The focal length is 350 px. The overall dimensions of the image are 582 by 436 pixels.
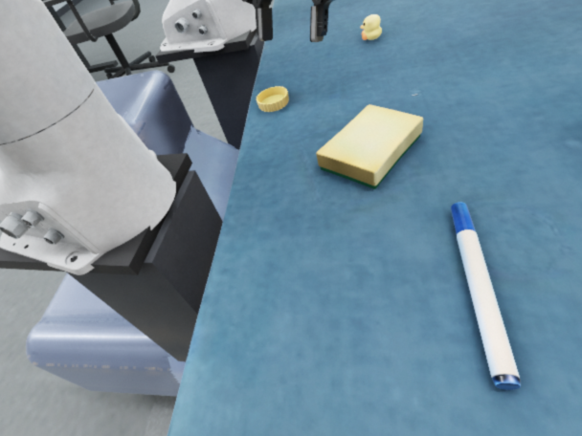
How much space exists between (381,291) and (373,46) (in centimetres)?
43.0

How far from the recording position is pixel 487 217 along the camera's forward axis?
310mm

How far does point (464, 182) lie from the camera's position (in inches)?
13.36

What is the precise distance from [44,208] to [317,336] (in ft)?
0.86

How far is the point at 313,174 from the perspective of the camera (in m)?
0.39

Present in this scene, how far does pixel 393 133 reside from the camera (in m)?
0.36

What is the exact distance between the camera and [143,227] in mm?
360

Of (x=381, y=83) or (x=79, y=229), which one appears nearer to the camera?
(x=79, y=229)

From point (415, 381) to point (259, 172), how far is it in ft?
0.86

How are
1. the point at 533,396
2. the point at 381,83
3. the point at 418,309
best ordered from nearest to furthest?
1. the point at 533,396
2. the point at 418,309
3. the point at 381,83

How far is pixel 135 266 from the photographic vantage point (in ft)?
1.13

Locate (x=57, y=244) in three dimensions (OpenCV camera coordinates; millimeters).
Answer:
(-259, 29, 369)

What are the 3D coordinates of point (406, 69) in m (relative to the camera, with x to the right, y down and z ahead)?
(0.161, -0.210, 0.486)

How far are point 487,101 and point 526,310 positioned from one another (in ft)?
0.84

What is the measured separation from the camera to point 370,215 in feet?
1.10

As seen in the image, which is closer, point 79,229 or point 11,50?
point 11,50

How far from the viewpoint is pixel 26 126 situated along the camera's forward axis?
0.26 m
